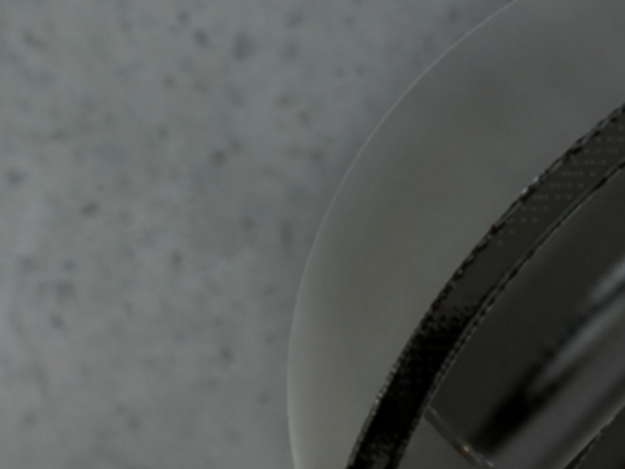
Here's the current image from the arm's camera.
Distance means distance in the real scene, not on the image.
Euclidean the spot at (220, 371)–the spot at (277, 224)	4 cm.
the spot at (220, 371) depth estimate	30 cm.
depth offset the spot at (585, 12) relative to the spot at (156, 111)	-8 cm.
